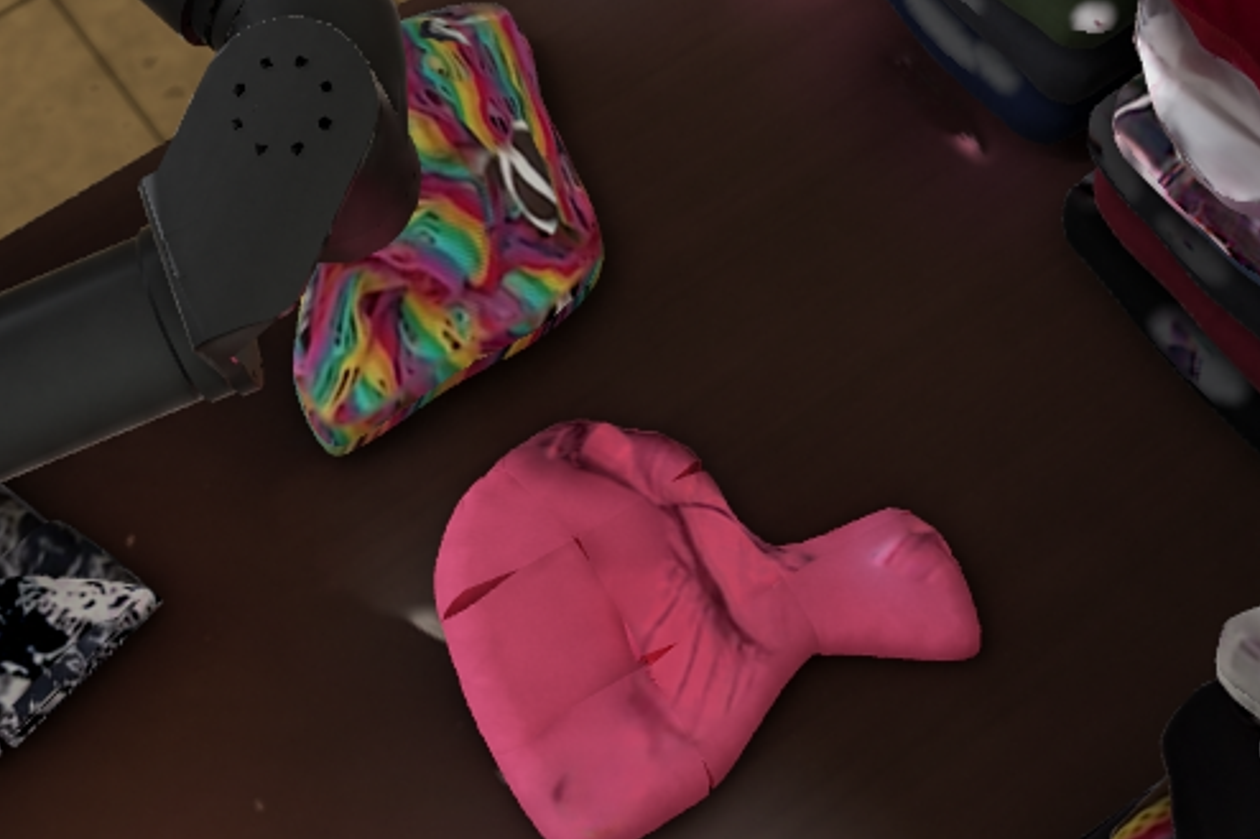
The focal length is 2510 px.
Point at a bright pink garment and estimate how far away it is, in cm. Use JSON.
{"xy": [570, 674], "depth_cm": 138.3}
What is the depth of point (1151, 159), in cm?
140.6
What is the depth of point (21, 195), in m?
2.496
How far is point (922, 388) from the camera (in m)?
1.503
